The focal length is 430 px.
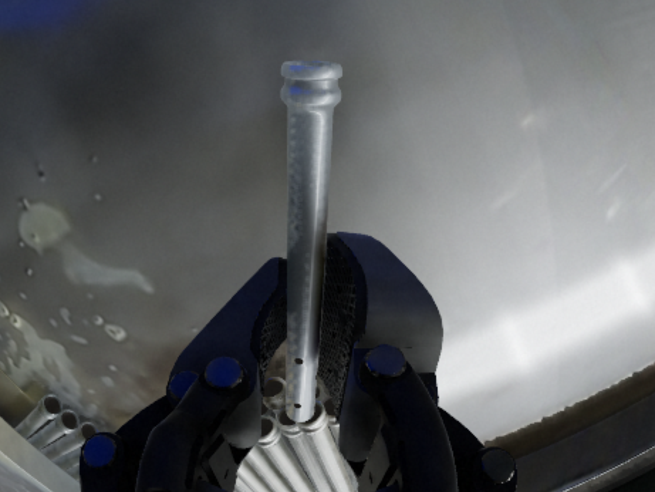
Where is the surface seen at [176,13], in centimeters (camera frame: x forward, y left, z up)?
(12.1, 4.9, 7.8)

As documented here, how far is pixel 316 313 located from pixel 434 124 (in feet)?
0.255

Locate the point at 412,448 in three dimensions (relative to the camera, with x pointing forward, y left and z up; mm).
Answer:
(66, -15, -34)

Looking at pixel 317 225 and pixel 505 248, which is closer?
pixel 317 225

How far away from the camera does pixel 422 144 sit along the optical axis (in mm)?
148

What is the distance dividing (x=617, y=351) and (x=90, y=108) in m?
0.294

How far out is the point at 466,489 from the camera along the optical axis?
0.246 ft

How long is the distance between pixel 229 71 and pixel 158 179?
0.162 feet

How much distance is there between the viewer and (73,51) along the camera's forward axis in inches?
4.86

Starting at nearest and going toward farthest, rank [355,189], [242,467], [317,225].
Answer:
[317,225]
[355,189]
[242,467]

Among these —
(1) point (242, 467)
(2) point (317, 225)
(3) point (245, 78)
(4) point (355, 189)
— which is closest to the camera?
(2) point (317, 225)

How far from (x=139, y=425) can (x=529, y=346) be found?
0.189 m

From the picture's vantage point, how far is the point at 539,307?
7.40 inches

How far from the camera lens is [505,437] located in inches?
9.54

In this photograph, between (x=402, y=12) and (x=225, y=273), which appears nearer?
(x=402, y=12)

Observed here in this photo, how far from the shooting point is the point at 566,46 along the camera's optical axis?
12.9 cm

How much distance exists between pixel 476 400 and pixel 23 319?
10.01 inches

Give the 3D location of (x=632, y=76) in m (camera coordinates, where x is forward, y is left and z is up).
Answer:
(0.133, -0.125, 0.069)

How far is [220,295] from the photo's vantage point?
0.178 meters

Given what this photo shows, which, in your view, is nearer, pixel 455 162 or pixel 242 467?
pixel 455 162

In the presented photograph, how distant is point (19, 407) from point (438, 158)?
0.299 meters

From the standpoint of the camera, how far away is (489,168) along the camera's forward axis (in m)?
0.153

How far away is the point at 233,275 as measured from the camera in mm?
173
